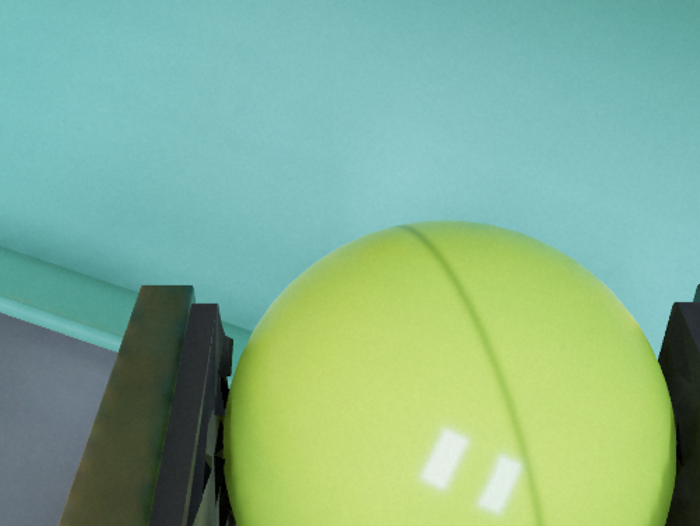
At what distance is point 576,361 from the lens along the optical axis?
0.065 m

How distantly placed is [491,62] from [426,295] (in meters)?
0.117

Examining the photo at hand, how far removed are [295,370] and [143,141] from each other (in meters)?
0.118

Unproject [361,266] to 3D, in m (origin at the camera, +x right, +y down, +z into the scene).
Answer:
(0.001, 0.000, 0.071)

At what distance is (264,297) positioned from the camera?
0.178 meters

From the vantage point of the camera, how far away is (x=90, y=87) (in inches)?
6.98

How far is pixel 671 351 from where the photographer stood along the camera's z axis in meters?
0.077

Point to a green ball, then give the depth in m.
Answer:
(493, 477), 0.062 m

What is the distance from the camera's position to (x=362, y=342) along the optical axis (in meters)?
0.066

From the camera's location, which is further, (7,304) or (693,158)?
(693,158)

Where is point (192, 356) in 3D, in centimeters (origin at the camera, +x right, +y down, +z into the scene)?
(-1.1, 0.7, 7.2)

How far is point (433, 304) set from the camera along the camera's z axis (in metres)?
0.066

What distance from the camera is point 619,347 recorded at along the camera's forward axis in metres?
0.069

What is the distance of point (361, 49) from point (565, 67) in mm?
35

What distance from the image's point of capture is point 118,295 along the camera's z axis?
0.167 m

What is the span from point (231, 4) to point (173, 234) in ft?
0.134

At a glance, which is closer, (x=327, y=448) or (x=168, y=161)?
(x=327, y=448)

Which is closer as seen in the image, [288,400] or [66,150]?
[288,400]
